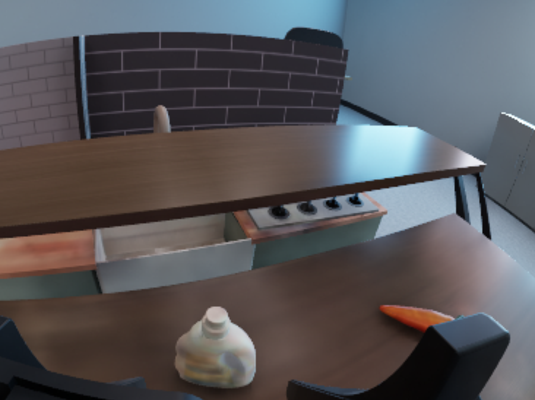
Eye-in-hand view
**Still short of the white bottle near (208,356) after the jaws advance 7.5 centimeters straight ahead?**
Nope

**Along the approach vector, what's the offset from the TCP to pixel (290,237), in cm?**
~42.0 centimeters

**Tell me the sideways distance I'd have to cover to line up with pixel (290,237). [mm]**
Right 135 millimeters

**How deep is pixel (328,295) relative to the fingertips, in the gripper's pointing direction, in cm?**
~17.2 centimeters

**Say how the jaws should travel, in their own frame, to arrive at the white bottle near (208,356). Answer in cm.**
Left 0.6 centimeters, down 2.5 centimeters, forward 5.1 centimeters

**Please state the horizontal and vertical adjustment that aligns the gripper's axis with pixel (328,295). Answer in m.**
Right 0.124 meters, down 0.058 meters

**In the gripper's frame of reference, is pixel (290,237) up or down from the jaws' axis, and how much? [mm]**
Down 84 millimeters

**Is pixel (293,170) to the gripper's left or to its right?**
Right

